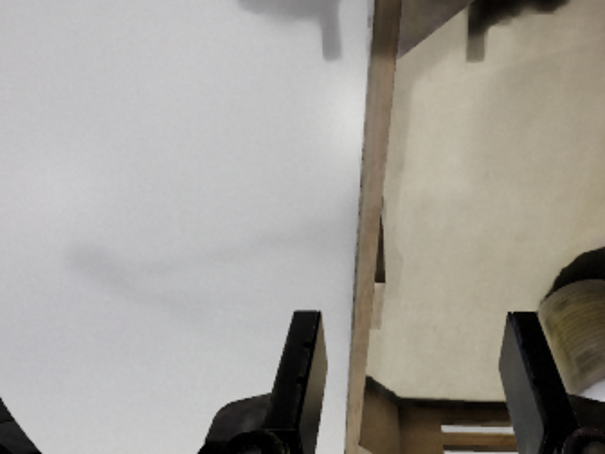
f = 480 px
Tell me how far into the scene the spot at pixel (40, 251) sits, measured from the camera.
Roughly 293 millimetres

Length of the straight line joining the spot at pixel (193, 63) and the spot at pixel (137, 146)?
Roughly 51 millimetres

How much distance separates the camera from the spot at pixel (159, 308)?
Roughly 307 millimetres

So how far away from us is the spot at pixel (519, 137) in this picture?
Roughly 215 millimetres

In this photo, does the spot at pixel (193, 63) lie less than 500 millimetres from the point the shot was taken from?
Yes

